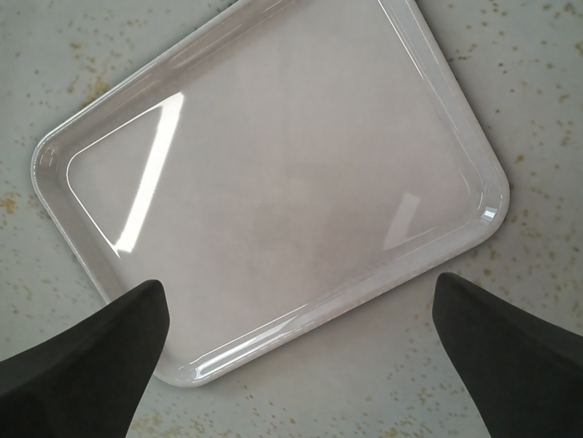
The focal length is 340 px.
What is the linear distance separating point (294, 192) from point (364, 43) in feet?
0.32

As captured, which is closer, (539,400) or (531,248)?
(539,400)

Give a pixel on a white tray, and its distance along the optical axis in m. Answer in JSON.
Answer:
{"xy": [236, 126], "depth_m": 0.216}

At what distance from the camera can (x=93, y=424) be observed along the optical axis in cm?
7.9

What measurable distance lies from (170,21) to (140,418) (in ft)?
0.91

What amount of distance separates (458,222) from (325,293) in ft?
0.31

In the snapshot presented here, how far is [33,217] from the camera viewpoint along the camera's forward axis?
240mm

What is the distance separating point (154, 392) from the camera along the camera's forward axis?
0.25 m

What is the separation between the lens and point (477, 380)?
97 millimetres

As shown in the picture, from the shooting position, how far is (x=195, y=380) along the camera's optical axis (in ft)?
0.76

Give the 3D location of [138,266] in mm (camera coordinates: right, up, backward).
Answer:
(-106, -33, -235)

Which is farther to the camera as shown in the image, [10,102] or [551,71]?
[10,102]

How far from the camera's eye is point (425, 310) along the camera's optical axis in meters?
0.23

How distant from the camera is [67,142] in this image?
22.3 centimetres

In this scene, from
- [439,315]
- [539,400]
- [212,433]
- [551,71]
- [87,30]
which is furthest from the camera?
[212,433]

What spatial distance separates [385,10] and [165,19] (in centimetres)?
13.5

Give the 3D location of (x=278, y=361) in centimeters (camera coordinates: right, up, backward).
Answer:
(-0.9, -10.0, -23.9)

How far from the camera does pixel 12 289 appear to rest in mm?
250
